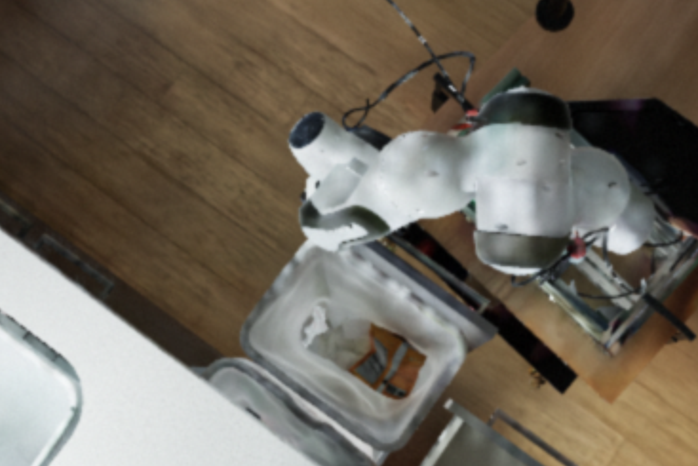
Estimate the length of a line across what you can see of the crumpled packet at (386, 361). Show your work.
True size ≈ 13.1 cm
Edges: (367, 352), (418, 378)
Size in the image = √((418 − 367)² + (378 − 352)²) = 57 px
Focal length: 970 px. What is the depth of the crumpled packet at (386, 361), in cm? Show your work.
Distance from the camera = focal length × true size ÷ size in the image = 970 × 13.1 ÷ 57 = 222.9 cm
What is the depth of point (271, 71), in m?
2.640
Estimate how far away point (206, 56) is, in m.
2.641
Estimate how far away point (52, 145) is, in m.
2.572
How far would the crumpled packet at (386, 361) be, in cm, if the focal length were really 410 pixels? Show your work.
Distance from the camera = focal length × true size ÷ size in the image = 410 × 13.1 ÷ 57 = 94.2 cm
